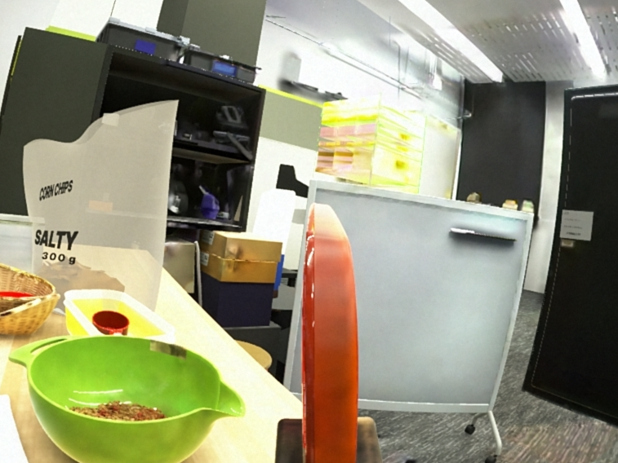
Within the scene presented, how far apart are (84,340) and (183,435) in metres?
0.18

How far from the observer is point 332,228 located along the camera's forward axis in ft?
0.38

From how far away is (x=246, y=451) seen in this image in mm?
392

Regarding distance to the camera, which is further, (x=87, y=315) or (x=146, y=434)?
(x=87, y=315)

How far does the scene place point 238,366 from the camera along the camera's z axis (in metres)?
0.62

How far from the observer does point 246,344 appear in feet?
5.41

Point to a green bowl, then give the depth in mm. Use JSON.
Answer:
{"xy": [117, 442], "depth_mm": 259}

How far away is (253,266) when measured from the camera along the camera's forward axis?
6.562ft

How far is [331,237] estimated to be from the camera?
0.10m

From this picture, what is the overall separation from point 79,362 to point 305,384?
0.42 meters

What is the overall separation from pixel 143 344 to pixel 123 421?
7.14 inches

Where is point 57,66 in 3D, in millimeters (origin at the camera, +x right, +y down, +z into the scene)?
(-1077, -707, 1454)

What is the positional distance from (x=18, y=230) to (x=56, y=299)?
26.3 cm

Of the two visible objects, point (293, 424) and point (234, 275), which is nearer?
point (293, 424)

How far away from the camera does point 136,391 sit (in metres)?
0.42

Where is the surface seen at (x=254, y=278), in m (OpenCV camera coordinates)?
(-0.268, 0.230, 2.011)

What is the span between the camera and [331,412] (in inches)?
3.07

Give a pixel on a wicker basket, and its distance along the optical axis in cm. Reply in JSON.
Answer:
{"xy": [6, 322], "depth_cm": 49.8}

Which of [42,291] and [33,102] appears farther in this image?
[33,102]

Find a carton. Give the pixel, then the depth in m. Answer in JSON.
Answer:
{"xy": [262, 250], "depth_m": 2.027}
